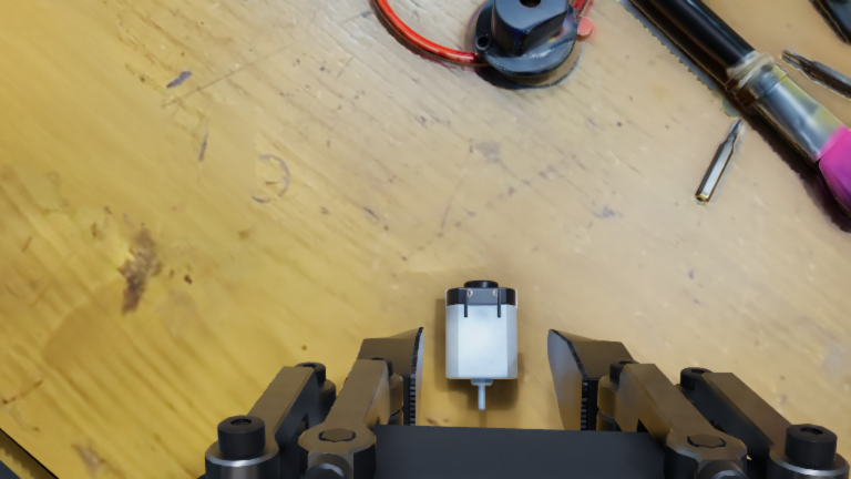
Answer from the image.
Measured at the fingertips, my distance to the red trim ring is 3.4 in.
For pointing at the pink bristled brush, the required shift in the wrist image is up.
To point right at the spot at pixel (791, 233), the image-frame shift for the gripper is up.
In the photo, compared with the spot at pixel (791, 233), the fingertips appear lower.
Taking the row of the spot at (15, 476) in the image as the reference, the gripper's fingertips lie above it.
